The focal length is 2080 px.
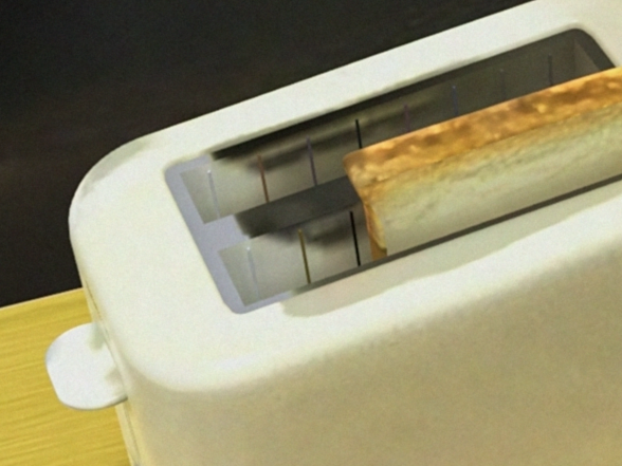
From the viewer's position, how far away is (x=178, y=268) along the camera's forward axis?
69.2 cm

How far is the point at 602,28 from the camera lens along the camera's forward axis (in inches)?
29.59

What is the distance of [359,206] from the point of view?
710 millimetres

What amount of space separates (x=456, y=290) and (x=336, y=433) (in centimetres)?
6.4

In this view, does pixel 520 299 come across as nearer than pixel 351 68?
Yes

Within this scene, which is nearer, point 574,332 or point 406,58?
point 574,332

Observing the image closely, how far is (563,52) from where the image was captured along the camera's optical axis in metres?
0.757

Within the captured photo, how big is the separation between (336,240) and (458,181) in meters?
0.058

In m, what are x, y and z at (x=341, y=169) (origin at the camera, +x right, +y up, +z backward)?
(0.011, 0.023, -0.756)

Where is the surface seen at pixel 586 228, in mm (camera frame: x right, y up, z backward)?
(90, 1, -684)

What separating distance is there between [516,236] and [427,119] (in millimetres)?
87

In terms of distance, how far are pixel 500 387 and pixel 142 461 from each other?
13.7cm

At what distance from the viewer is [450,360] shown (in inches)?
27.09

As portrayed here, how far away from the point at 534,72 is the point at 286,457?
0.174 meters

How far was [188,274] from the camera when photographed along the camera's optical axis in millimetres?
689

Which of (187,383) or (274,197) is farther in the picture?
(274,197)

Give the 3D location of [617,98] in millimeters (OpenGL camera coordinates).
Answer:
(99, 44, -680)

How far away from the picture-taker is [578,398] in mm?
727

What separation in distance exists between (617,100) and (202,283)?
14.8 cm

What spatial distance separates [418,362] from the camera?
0.683m

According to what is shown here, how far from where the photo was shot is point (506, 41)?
75.3 cm
